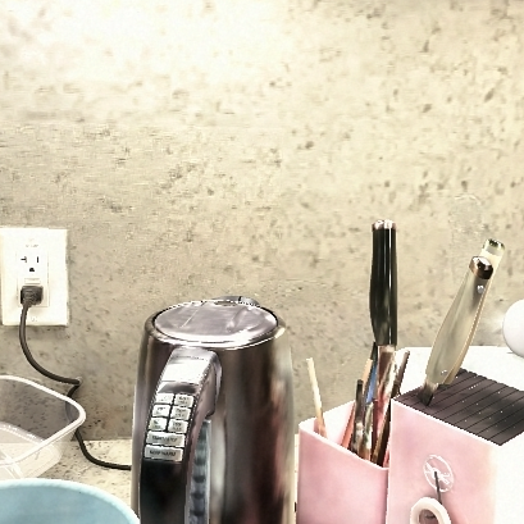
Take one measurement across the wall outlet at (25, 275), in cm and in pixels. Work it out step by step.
True span ≈ 6.9 cm
Endpoints: (1, 276), (65, 275)
Span in pixels = √((65 - 1)² + (276 - 275)²) = 64 px
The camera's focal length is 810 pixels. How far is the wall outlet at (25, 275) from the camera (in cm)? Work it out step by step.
Depth = focal length × true span / span in pixels = 810 × 6.9 / 64 = 87.3 cm
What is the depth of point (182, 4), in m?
0.878
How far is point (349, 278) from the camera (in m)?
0.983
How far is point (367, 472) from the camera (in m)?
0.625
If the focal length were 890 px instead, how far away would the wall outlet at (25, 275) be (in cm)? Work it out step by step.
Depth = focal length × true span / span in pixels = 890 × 6.9 / 64 = 96.0 cm
